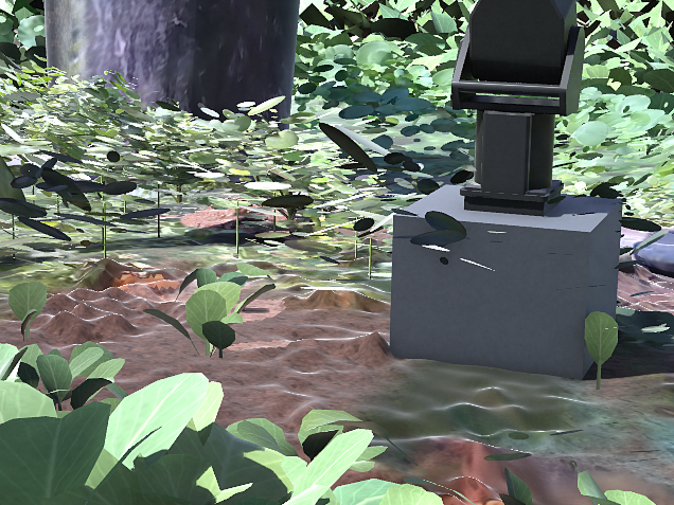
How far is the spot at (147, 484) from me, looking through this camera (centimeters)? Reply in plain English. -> Along the camera's viewing axis, the spot at (147, 484) is 67 centimetres out.
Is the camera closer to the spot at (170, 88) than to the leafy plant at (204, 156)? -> No.
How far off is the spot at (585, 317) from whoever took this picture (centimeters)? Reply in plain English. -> The spot at (585, 317) has a depth from the camera of 103 centimetres.
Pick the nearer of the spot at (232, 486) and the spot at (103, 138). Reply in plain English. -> In the depth comparison of the spot at (232, 486) and the spot at (103, 138), the closer one is the spot at (232, 486).
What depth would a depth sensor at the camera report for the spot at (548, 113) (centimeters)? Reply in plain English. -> The image puts the spot at (548, 113) at a depth of 106 centimetres.
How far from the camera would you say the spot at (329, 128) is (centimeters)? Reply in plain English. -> The spot at (329, 128) is at a depth of 119 centimetres.
